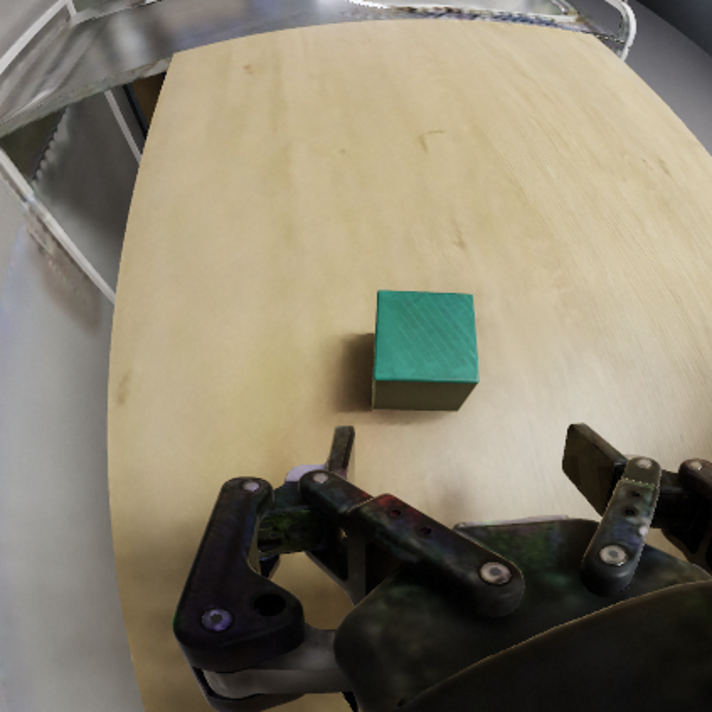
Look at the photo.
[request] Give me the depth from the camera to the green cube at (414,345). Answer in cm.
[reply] Roughly 20.3 cm.
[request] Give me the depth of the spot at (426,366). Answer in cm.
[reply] Roughly 19.8 cm.
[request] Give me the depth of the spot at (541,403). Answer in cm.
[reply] Roughly 24.1 cm.
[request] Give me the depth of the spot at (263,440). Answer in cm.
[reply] Roughly 23.7 cm.
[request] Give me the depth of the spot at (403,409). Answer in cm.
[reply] Roughly 24.0 cm.
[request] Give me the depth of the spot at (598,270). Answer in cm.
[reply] Roughly 28.0 cm.
